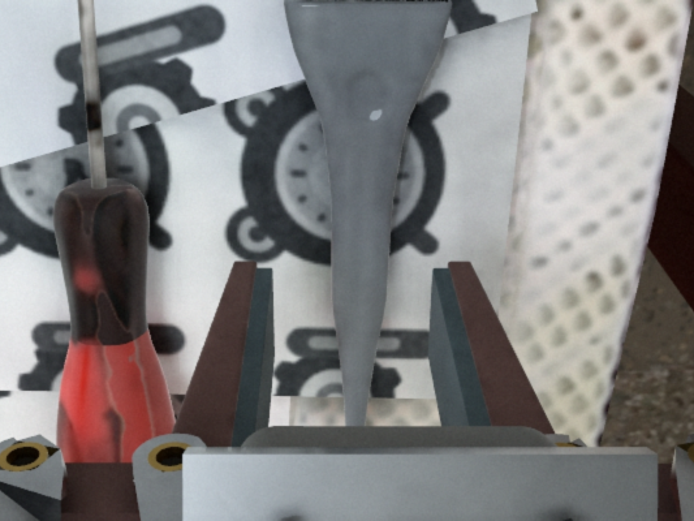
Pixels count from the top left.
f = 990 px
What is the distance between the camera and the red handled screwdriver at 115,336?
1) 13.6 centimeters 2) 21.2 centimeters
2) 21.2 centimeters

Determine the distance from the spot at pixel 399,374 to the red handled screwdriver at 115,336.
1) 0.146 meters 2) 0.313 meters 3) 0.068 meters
3) 0.068 meters

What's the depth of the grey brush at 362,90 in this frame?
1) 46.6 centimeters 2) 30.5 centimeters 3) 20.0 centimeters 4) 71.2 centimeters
3) 20.0 centimeters

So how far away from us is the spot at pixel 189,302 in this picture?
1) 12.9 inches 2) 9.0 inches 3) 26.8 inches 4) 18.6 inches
2) 9.0 inches

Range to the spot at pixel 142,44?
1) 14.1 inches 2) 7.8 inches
2) 7.8 inches

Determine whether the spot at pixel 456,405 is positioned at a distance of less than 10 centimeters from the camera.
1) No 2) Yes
1) No

